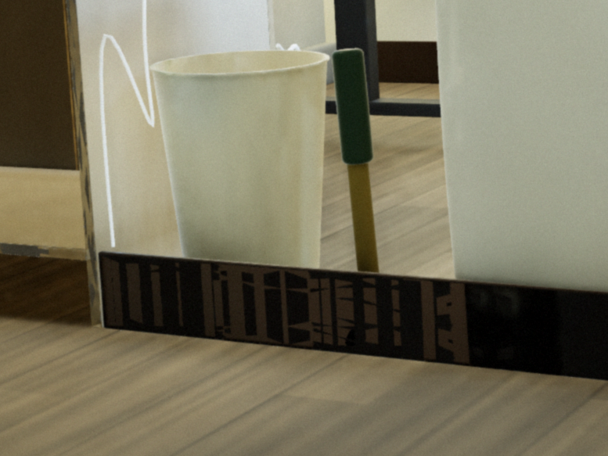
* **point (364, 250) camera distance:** 2.51 m
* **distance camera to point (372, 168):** 3.83 m
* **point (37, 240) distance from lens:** 2.76 m
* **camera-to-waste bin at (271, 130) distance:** 2.61 m
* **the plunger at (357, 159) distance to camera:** 2.49 m
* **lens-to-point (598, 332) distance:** 2.31 m
